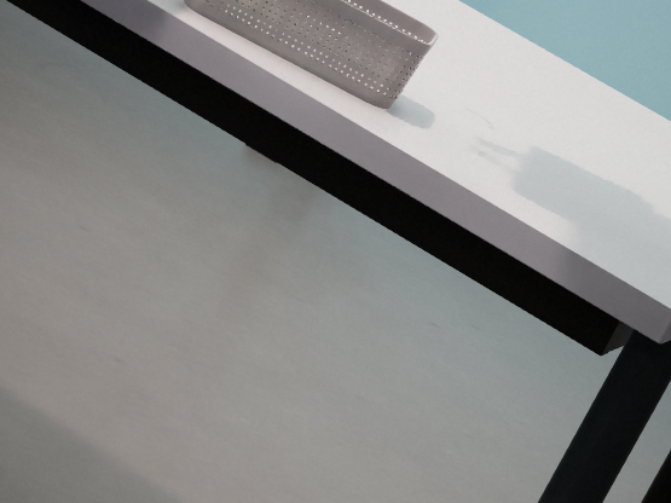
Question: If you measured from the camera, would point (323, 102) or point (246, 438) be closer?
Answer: Point (323, 102)

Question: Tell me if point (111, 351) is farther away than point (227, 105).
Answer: Yes

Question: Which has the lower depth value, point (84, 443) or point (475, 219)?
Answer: Point (475, 219)

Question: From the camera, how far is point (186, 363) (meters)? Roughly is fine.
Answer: 4.0 meters

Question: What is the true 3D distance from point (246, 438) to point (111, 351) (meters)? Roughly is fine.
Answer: 0.2 meters

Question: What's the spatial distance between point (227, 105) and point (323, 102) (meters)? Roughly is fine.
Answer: 0.1 meters

